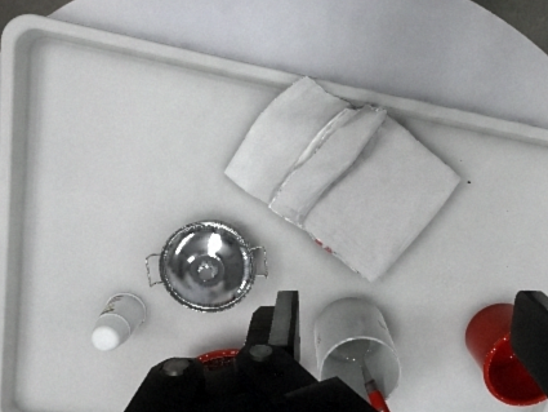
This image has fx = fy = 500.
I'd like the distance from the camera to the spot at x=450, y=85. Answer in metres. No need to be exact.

roughly 0.51 m

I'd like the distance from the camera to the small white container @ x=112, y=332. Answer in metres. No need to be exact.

roughly 0.50 m

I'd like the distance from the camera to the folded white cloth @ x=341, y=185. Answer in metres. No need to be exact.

roughly 0.51 m

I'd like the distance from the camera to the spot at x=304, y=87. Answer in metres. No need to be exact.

roughly 0.48 m

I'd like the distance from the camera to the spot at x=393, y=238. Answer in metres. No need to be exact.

roughly 0.51 m

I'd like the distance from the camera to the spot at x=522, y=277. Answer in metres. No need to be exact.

roughly 0.55 m

